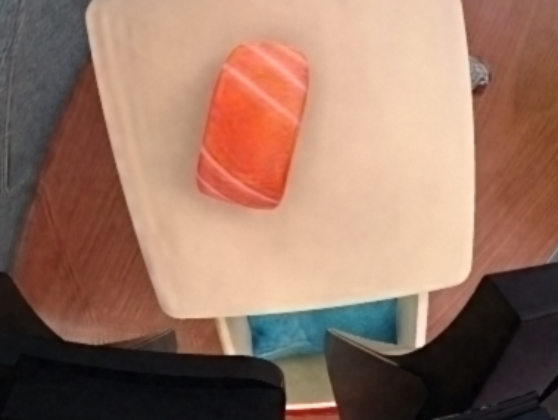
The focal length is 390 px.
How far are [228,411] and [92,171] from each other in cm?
26.6

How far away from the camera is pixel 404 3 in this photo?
0.122 m

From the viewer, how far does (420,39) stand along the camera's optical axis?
127mm

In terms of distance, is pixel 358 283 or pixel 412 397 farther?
pixel 358 283

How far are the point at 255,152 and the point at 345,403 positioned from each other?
90 mm

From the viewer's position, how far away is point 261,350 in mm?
261

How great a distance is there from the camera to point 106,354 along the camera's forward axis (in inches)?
1.49

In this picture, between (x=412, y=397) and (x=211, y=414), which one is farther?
(x=412, y=397)

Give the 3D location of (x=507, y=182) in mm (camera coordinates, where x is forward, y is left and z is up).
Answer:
(252, -166, 15)

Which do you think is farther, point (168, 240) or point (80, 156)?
point (80, 156)

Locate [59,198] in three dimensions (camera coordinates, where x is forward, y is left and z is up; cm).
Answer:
(27.3, 17.0, 0.4)

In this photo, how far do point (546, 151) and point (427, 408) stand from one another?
0.831 feet

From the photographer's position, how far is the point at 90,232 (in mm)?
283

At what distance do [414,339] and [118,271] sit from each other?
22.3cm

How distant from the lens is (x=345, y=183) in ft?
0.492

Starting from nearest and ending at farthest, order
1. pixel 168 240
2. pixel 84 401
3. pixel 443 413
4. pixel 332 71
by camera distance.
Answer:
pixel 84 401, pixel 443 413, pixel 332 71, pixel 168 240

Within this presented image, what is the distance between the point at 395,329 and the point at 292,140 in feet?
0.624

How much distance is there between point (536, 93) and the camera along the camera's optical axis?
225 mm

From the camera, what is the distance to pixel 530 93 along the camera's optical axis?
0.226 metres

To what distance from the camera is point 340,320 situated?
0.255 m

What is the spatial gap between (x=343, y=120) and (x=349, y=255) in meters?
0.057

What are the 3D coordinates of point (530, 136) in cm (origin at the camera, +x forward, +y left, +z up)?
(23.8, -18.1, 4.6)

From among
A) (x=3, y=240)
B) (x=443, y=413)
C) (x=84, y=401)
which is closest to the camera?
(x=84, y=401)
